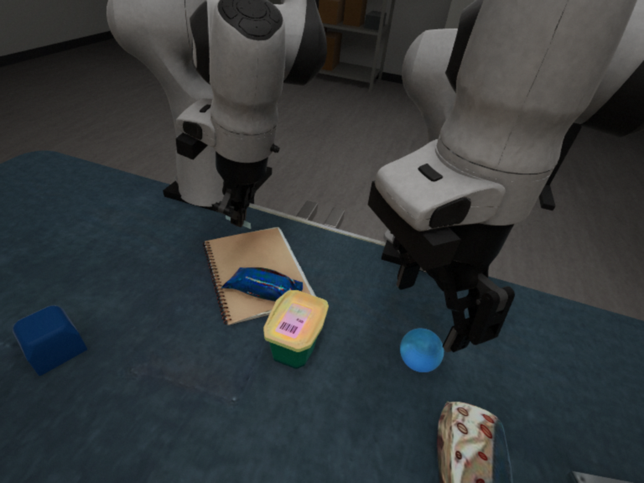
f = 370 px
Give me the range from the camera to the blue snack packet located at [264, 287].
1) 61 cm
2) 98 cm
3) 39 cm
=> 1)
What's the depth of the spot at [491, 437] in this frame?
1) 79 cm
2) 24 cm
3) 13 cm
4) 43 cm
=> 4)
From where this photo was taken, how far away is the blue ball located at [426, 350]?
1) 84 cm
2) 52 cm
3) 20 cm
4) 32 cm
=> 2)
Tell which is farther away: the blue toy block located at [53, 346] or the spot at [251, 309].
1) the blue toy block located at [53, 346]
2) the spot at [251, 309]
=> 2)
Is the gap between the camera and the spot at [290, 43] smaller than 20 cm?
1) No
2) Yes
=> 1)
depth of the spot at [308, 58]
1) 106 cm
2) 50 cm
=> 2)
